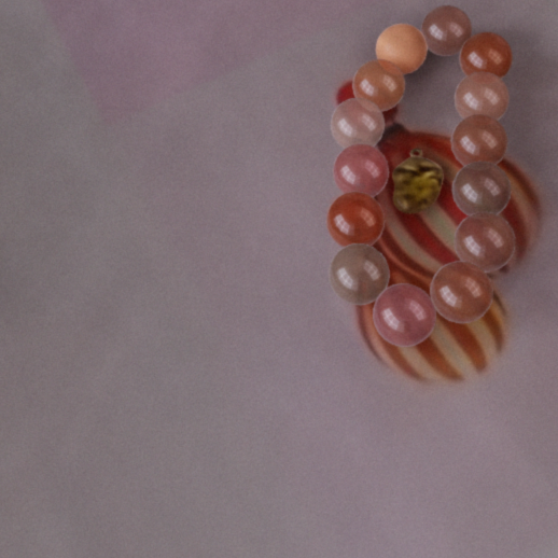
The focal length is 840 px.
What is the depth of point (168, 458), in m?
0.13
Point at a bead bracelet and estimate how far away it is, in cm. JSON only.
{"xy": [474, 192], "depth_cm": 14.7}
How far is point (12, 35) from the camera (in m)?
0.19
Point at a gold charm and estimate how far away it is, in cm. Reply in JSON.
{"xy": [419, 180], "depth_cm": 15.6}
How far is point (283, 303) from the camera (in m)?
0.15
